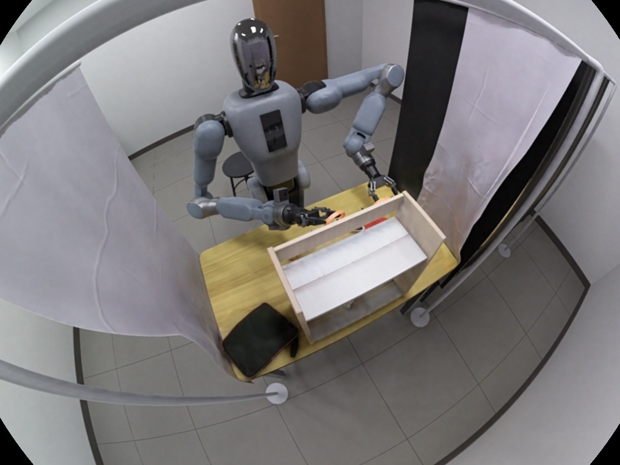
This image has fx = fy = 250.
> Work out how far the black case near <274, 334> is from the wooden rack near <408, 238>. Roughly is fine.
around 55 cm
> In three-dimensional space, how far apart are pixel <433, 227> and pixel <350, 220>? Roughly is fine.
around 21 cm
> how far pixel <266, 45> from pixel <290, 114>
Roughly is fine.
around 26 cm
> How far does the wooden rack near <408, 238> lie from the point of view of this shot? Roughly is fine.
around 69 cm
> Pick the farther one: pixel <266, 45> or the black case near <274, 334>.
the black case near <274, 334>
> What's the distance from my viewpoint to pixel <198, 136>? Roughly is fine.
around 73 cm
> Tell me how far into the scene pixel <433, 227> sits, measured from the camera. Roughly is fine.
around 58 cm
> Which is closest to the camera between pixel <350, 220> and pixel <294, 112>?
pixel <350, 220>
